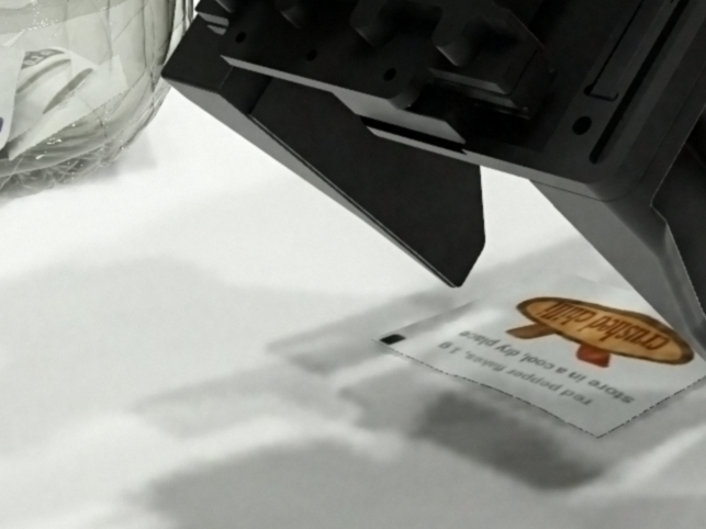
1. Which of the two, the condiment packet at (604, 368) or pixel (221, 295), is further from the camera? Answer in a sentence.
My answer is pixel (221, 295).
2. nearer the camera? pixel (172, 493) or pixel (675, 19)
Tell me briefly.
Pixel (675, 19), I think.
3. What's the camera depth reading for pixel (656, 428)? Tell me briefly.
37.1 cm, roughly.
4. For this photo, is pixel (339, 324) or pixel (414, 36) closer to the camera? Answer in a sentence.
Pixel (414, 36) is nearer.
5. Can you estimate how far the condiment packet at (604, 368) is from pixel (339, 324)? Tell me briefly.
roughly 6.4 cm
6. Distance from pixel (675, 19) to pixel (221, 295)? Tell me briefly.
About 16.5 cm apart.
7. For this image, determine the depth of pixel (613, 452). Answer in a sentence.
It's roughly 36.4 cm from the lens.
8. I need the actual distance from pixel (172, 493) to pixel (656, 428), not the on-screen one. Tell me briefly.
~8.9 cm
